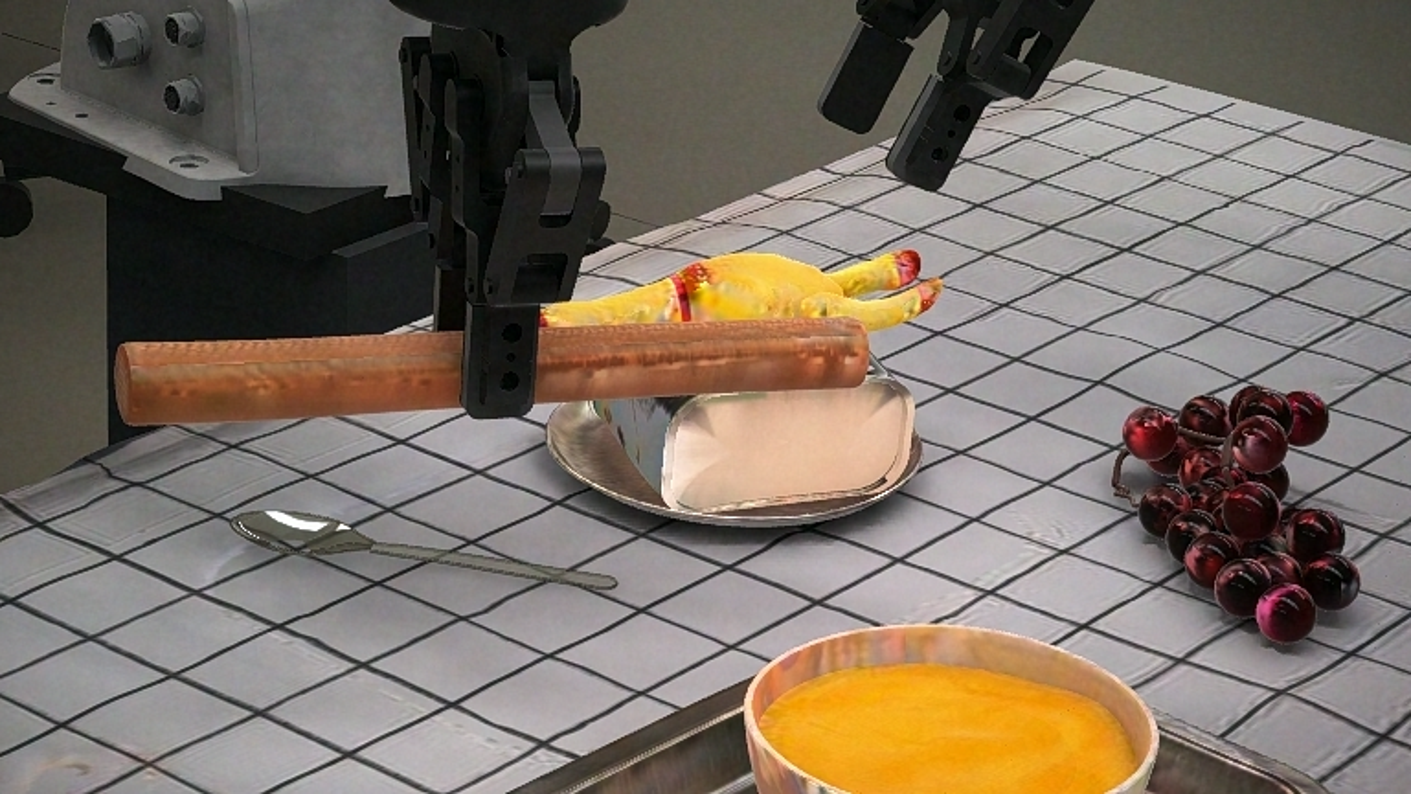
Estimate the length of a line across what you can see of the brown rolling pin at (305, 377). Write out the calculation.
True size ≈ 10.5 cm
Edges: (115, 384), (460, 372)
Size in the image = √((460 − 115)² + (384 − 372)²) = 345 px
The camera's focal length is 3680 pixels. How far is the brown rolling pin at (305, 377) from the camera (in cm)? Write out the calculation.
Distance from the camera = focal length × true size / size in the image = 3680 × 10.5 / 345 = 112.0 cm
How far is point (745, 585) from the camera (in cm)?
125.1
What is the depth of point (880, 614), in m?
1.235
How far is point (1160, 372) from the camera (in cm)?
145.1
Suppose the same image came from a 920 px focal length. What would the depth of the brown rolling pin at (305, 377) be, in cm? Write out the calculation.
Distance from the camera = focal length × true size / size in the image = 920 × 10.5 / 345 = 28.0 cm
